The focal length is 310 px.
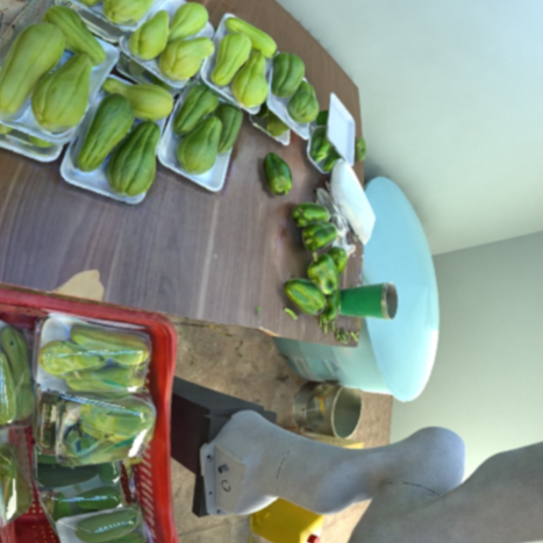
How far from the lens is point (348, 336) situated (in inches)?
33.53

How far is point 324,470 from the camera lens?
35.6 centimetres

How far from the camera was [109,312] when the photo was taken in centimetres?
42.9

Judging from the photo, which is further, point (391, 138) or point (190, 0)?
point (391, 138)

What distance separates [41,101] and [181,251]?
313 millimetres

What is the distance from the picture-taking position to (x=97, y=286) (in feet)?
1.237

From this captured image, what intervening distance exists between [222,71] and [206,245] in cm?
31.3

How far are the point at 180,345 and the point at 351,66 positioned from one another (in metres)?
1.484

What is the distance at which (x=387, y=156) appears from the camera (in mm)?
1678

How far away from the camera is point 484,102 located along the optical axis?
1142mm

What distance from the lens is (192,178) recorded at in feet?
1.596

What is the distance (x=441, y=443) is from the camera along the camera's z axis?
0.327 metres

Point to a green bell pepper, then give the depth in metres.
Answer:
(302, 219), 0.666 metres

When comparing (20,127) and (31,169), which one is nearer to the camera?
(20,127)

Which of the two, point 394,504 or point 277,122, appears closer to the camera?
point 394,504

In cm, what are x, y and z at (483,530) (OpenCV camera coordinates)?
(21.2, 24.2, 17.4)

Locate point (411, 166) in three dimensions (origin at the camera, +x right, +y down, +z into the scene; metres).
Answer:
(0.878, -0.654, 1.743)

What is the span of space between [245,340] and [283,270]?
3.660ft
